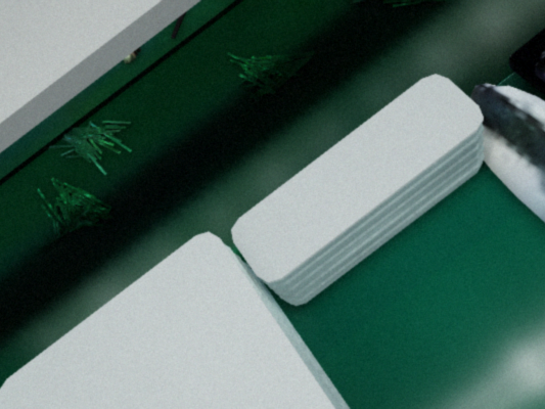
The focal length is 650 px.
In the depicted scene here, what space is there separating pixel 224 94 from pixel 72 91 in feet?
1.768

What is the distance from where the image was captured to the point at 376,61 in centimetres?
90.1

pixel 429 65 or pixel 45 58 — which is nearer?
pixel 45 58

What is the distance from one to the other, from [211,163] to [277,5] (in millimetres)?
276

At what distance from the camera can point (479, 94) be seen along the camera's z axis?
30.45 inches

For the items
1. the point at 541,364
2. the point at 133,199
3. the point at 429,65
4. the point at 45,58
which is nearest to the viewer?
the point at 45,58

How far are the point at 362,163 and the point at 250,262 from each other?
0.164 meters

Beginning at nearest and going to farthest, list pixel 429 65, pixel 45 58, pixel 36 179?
pixel 45 58
pixel 429 65
pixel 36 179

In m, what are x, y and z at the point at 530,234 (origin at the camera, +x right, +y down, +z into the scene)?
(0.292, 0.034, 0.736)

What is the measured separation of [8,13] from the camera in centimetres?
45.8

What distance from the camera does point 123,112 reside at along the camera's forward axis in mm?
1004

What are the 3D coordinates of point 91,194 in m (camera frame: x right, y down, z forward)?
(-0.268, -0.014, 0.957)

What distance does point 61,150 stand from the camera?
1.011 meters

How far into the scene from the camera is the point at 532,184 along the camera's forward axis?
72.3 centimetres

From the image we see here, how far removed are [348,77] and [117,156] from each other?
36.2 cm

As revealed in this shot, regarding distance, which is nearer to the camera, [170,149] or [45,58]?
[45,58]

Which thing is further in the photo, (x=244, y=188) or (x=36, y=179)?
(x=36, y=179)

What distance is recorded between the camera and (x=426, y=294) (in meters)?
0.744

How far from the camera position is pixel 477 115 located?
0.690 m

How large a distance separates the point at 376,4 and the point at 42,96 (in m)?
0.639

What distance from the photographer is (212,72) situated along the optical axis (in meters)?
0.983

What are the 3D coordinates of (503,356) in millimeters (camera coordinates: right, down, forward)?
(247, 163, 694)

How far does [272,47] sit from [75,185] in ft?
1.187
